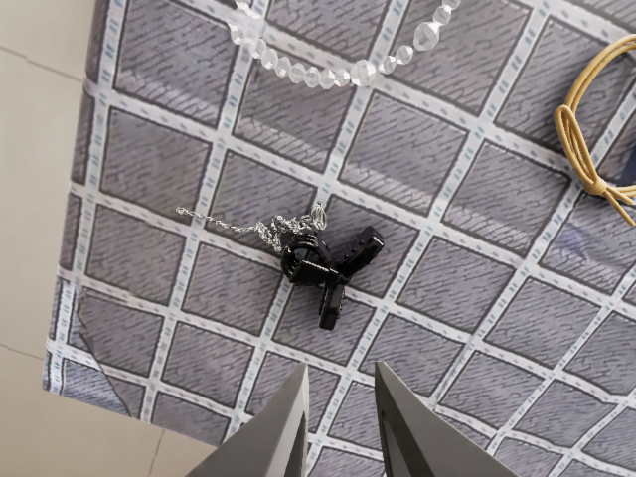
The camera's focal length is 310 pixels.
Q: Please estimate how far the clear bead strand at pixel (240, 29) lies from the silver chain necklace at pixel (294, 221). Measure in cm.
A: 6.7 centimeters
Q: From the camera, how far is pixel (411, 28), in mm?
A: 103 millimeters
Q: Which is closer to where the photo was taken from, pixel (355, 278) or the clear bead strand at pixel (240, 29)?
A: The clear bead strand at pixel (240, 29)
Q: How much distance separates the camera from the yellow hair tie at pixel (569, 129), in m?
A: 0.106 meters
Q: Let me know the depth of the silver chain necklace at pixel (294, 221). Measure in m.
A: 0.121 meters
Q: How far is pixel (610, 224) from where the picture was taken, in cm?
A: 11.9 centimeters
